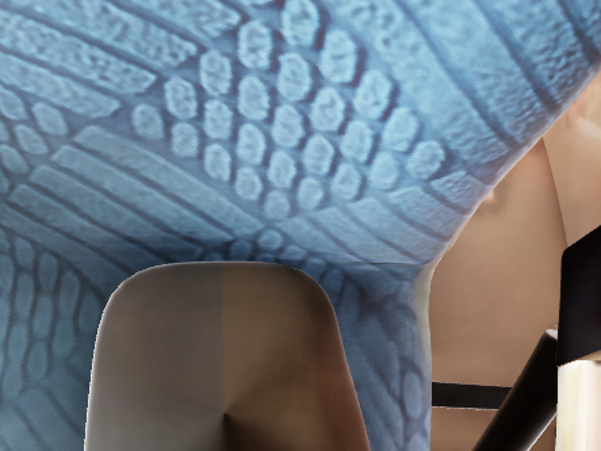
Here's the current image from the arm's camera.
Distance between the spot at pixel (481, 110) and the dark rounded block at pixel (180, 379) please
9.3cm.
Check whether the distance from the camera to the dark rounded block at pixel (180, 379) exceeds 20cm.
No.
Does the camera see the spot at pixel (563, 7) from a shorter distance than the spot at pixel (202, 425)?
Yes.
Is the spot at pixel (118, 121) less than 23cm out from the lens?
Yes.
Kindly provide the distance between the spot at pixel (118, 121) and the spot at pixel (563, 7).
9.9cm.
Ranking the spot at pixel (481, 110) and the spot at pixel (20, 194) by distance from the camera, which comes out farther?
The spot at pixel (20, 194).
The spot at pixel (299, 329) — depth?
12.4cm.
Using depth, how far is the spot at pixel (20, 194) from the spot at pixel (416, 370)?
14.9cm.
